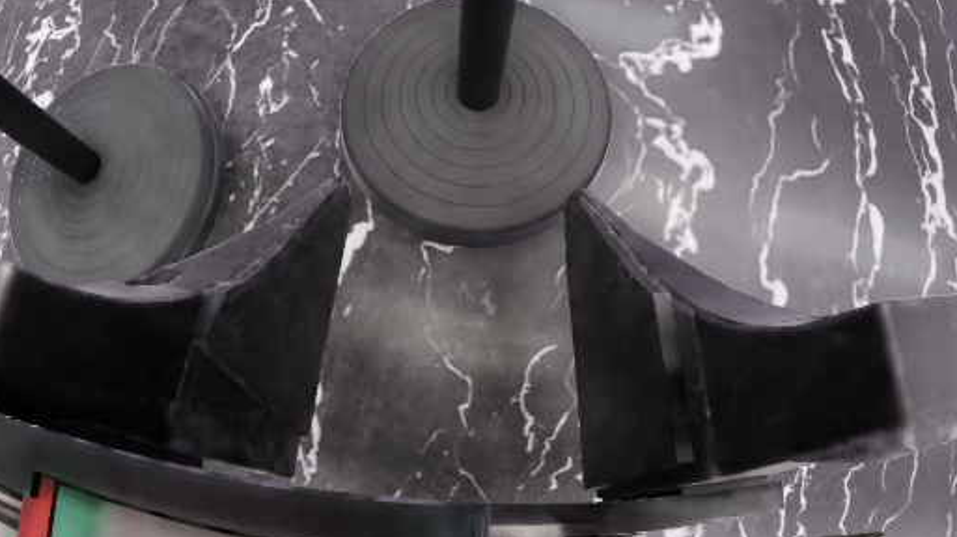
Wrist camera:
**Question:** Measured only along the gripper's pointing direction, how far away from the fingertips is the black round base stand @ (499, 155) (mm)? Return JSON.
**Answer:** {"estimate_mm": 38}

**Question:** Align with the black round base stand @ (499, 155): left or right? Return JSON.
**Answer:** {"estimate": "right"}

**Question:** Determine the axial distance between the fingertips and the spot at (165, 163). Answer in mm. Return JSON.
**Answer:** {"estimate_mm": 31}

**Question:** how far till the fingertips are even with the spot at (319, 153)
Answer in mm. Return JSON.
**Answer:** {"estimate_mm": 49}

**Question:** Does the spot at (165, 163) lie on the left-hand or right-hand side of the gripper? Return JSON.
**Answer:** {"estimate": "left"}

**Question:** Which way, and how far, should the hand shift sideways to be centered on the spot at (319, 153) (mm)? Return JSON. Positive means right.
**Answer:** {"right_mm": -56}

